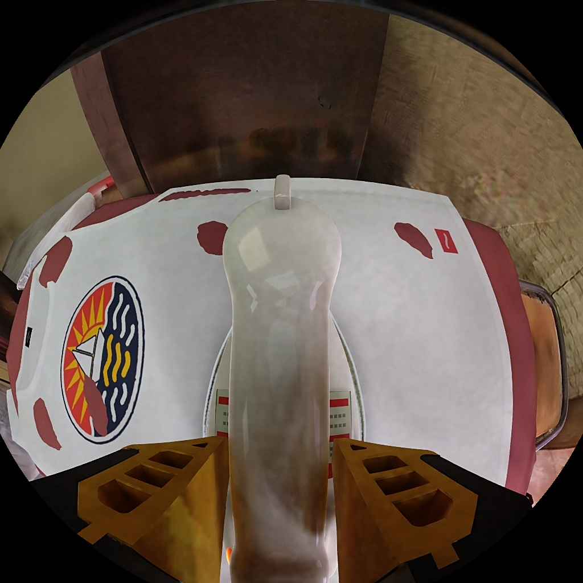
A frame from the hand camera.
Q1. What depth would a depth sensor at the camera report for the surface at (254,492)?
A1. ~4.4 cm

Q2. What depth would a depth sensor at the camera report for the surface at (394,412)?
A2. ~14.6 cm

Q3. What depth would a depth sensor at the camera report for the surface at (225,294)?
A3. ~19.3 cm

Q4. What depth would a depth sensor at the camera report for the surface at (165,280)?
A4. ~19.7 cm

